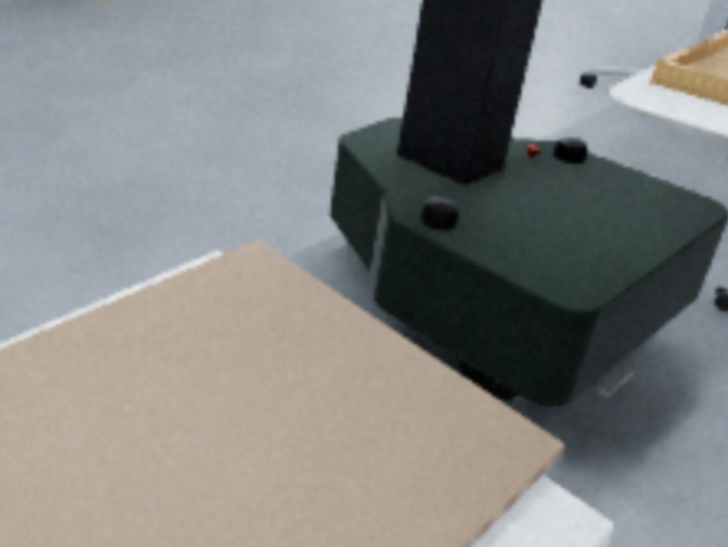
**Question:** Report the depth value at the spot at 644,368. (Unit: centimeters) Digits only.
**Answer:** 181

**Question:** The spot at 431,73: less than 100 cm from camera?
**Answer:** No

**Question:** Could you estimate how far the spot at 211,447 is from the camera (centimeters)? Digits only.
**Answer:** 79

**Question:** Is the spot at 486,276 further away from the camera than the spot at 690,207?
**Answer:** No

**Question:** How far off is the spot at 24,417 from whoever took this picture (centimeters)? Digits only.
**Answer:** 77

**Question:** So how far away from us is the spot at 34,194 in this picture (centimeters)? Digits only.
**Answer:** 198

**Question:** What distance is there between the spot at 34,194 and the spot at 644,368 (centimeters)? Digits only.
**Answer:** 148

